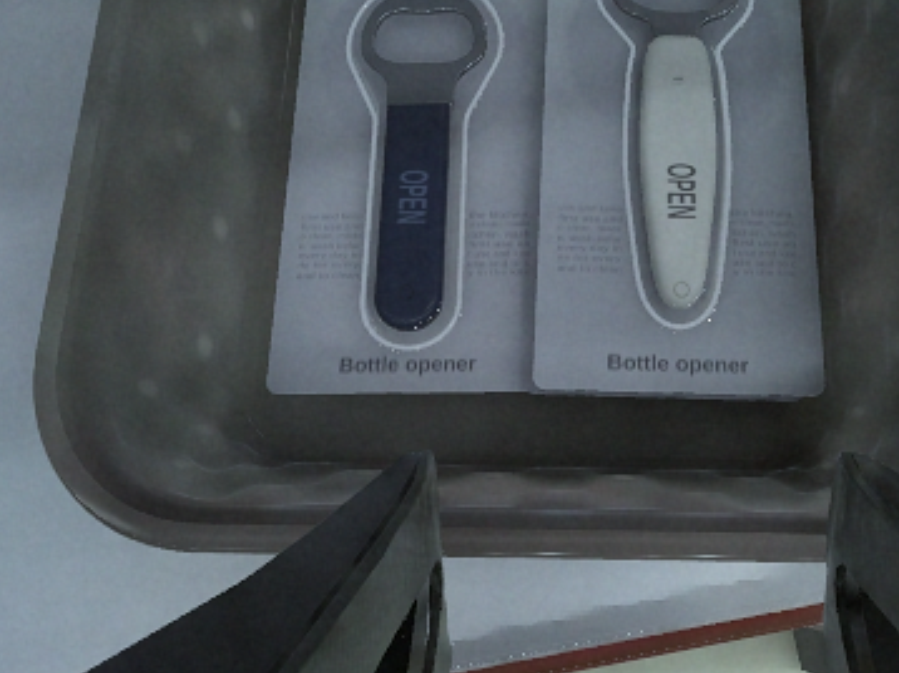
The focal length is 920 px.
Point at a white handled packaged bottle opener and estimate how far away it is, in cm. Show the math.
Pixel: (634, 239)
Endpoints: (542, 123), (808, 129)
Apparent span = √((808 − 542)² + (129 − 123)²) = 266 px
Real span ≈ 7.2 cm
Depth = focal length × real span ÷ apparent span = 920 × 7.2 ÷ 266 = 24.9 cm
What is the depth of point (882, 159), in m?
0.223
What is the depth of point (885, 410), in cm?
20.6
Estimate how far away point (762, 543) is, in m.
0.168
